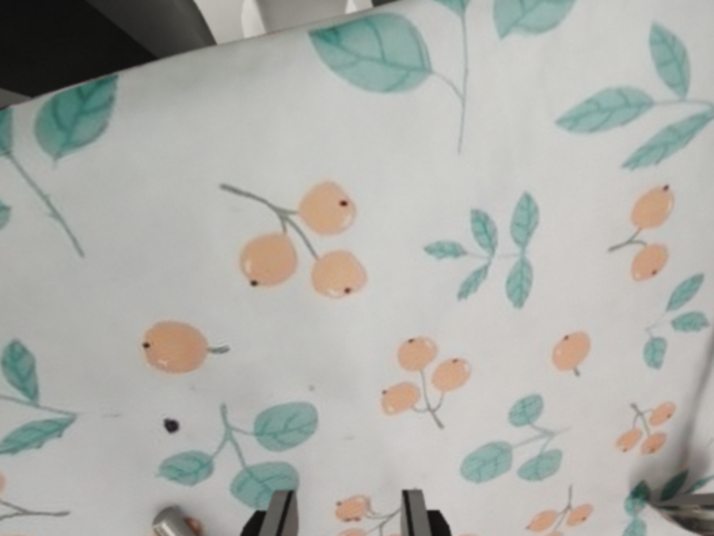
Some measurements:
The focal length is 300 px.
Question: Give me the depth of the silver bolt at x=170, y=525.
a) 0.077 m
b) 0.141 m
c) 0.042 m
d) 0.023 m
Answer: b

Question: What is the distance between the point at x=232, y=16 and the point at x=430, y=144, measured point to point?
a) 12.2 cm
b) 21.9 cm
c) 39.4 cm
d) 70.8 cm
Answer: d

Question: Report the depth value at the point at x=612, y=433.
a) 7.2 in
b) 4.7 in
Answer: a

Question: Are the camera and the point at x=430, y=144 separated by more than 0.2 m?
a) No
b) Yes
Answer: a

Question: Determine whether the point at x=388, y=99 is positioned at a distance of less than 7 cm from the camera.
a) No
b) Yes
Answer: a

